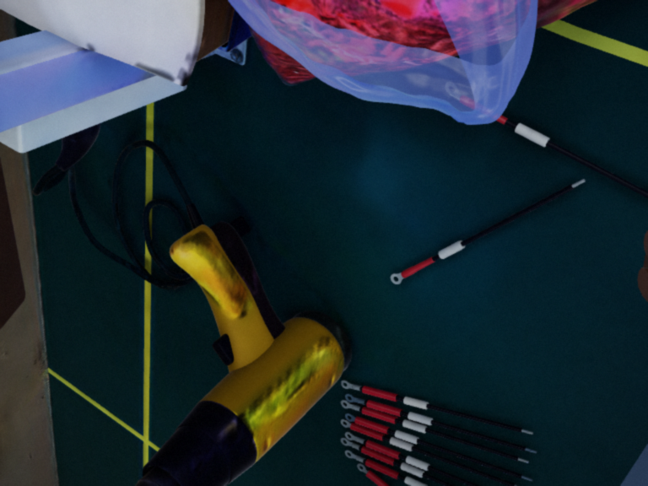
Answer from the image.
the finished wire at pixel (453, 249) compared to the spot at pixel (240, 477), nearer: the finished wire at pixel (453, 249)
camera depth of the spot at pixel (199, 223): 71.3 centimeters
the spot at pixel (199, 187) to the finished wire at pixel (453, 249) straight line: 29.0 centimeters
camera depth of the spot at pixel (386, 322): 70.4 centimeters
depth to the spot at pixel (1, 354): 99.9 centimeters
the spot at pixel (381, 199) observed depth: 64.3 centimeters
